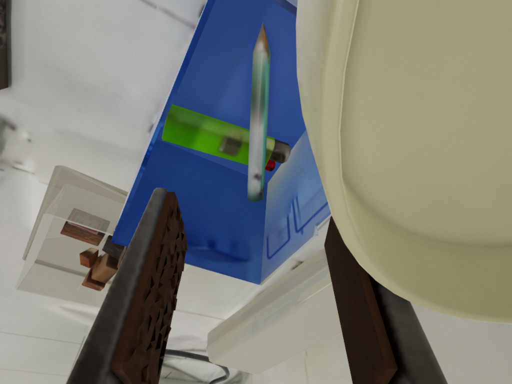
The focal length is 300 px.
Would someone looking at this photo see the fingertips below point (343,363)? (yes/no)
No
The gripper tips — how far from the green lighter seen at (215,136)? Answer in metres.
0.106 metres
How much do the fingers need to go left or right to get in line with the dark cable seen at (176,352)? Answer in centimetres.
11.3 centimetres left
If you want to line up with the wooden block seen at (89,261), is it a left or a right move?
Left
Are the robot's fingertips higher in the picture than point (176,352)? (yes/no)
Yes
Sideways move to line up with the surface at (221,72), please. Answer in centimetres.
2.0 centimetres left
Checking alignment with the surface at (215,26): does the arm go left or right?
Left
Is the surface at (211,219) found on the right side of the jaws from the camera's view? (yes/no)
No
